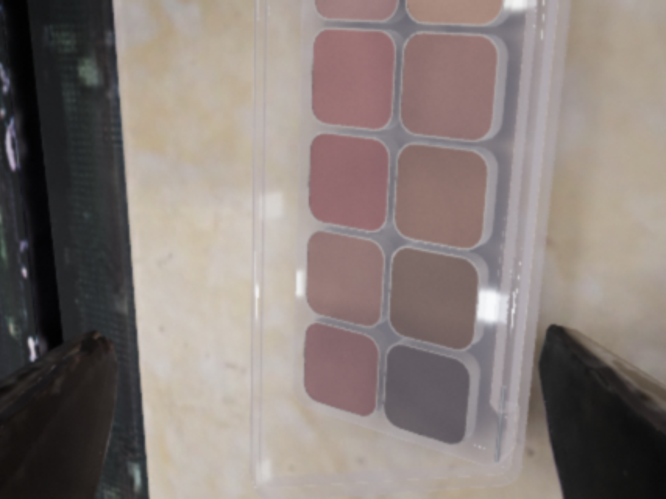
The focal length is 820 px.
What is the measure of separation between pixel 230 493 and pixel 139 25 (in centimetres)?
12.2

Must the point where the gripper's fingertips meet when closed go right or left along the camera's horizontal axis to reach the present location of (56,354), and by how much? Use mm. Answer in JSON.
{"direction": "left", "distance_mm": 43}

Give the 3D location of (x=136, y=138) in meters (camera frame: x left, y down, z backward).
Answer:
(0.050, -0.028, -0.208)

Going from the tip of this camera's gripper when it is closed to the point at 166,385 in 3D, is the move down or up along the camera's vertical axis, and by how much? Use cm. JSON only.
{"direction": "down", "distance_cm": 2.3}

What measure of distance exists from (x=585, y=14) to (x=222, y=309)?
110 millimetres

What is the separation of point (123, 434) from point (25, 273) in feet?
0.178

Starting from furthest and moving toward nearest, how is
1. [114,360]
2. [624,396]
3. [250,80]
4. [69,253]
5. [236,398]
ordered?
[69,253] → [236,398] → [250,80] → [114,360] → [624,396]

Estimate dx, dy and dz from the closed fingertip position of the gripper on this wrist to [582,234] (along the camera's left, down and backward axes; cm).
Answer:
(-4.9, -1.6, -1.3)

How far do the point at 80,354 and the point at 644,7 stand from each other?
0.113m

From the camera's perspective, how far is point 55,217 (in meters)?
0.233

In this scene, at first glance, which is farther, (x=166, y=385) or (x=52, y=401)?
(x=166, y=385)

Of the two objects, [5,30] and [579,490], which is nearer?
[579,490]

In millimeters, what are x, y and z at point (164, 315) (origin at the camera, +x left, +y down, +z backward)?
(44, 17, -217)

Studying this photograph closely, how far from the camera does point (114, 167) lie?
218mm

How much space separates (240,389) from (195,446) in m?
0.025

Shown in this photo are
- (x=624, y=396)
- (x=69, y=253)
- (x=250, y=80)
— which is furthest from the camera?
(x=69, y=253)

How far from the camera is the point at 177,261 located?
8.28 inches

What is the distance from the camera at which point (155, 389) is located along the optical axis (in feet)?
0.735

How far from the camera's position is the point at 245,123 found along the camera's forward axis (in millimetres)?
191

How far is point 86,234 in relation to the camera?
228 mm

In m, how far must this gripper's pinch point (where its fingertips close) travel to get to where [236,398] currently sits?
0.075

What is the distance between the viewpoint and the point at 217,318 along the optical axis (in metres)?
0.208

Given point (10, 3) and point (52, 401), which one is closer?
point (52, 401)

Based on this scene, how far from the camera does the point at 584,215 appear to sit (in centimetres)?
15.6

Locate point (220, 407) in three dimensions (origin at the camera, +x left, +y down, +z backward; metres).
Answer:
(0.029, 0.041, -0.214)

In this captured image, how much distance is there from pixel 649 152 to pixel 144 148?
0.397 ft

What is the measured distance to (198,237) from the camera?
205mm
